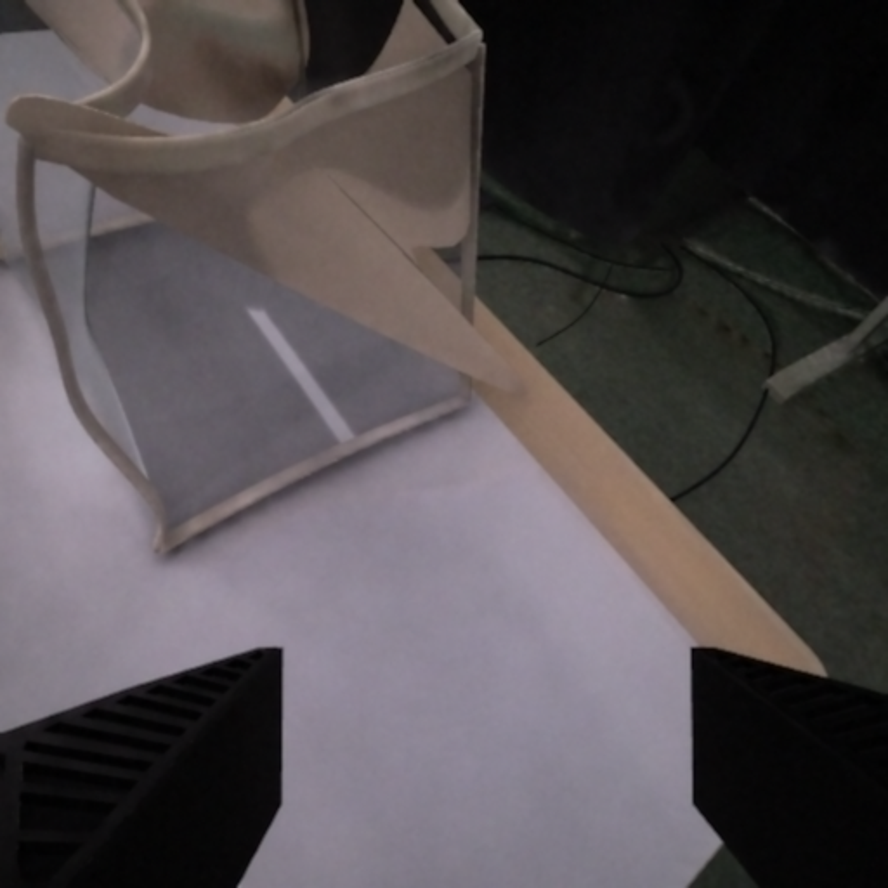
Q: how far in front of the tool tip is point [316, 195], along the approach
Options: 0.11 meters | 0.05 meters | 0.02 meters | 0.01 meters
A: 0.11 meters
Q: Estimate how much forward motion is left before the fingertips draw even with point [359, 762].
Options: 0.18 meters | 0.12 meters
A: 0.18 meters
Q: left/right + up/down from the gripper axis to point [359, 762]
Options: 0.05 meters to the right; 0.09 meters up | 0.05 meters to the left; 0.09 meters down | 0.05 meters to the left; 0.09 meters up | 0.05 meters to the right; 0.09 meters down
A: 0.05 meters to the left; 0.09 meters down
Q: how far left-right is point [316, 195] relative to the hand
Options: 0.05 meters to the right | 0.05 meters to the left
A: 0.05 meters to the left
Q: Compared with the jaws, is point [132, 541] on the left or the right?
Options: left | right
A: left
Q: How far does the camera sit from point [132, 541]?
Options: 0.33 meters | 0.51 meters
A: 0.33 meters
